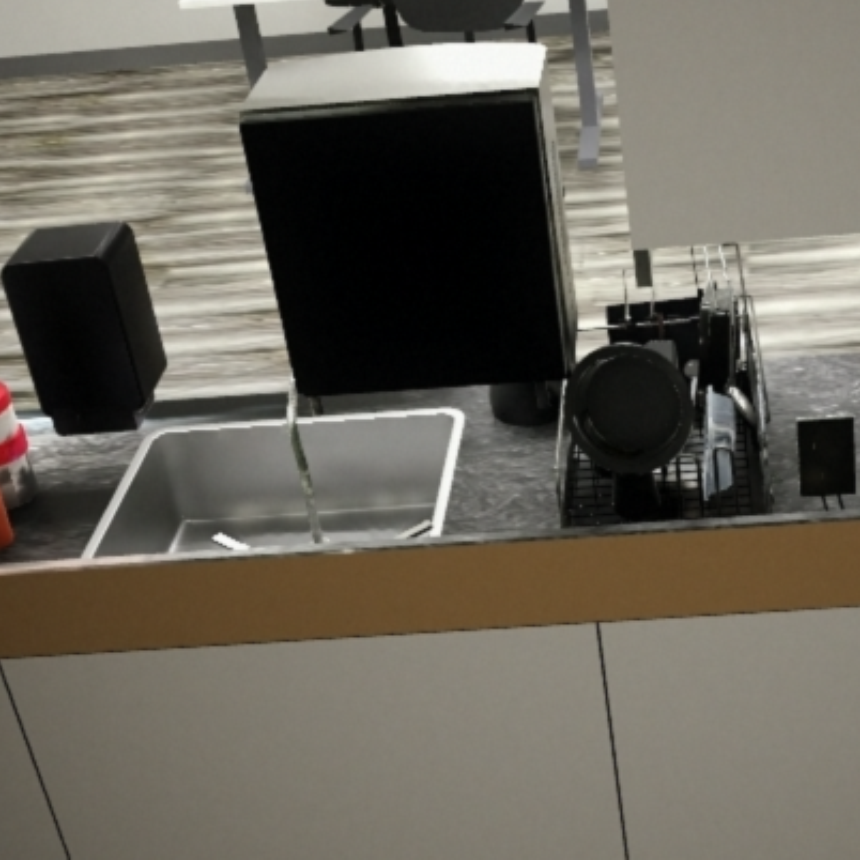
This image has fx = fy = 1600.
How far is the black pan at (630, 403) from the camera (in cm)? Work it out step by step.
True size ~ 18.2 cm
Opposite edges: (627, 342), (627, 474)
Apparent size = 474 - 342 = 132 px
Distance from the camera = focal length * true size / apparent size = 1600 * 18.2 / 132 = 220.6 cm
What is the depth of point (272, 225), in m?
1.859
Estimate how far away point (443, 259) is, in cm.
187.9
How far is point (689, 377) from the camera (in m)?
2.454
